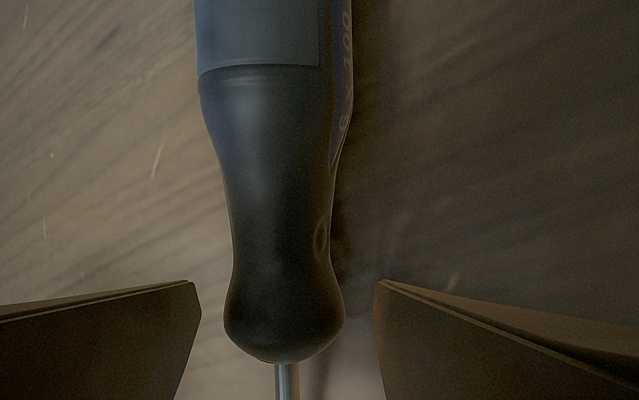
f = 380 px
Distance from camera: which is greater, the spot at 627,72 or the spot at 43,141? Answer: the spot at 43,141
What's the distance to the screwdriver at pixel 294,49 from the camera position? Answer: 6.7 cm
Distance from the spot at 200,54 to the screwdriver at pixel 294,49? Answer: 1.9 cm
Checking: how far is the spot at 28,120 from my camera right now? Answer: 15.2 cm
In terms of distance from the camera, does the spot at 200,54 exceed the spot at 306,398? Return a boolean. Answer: false
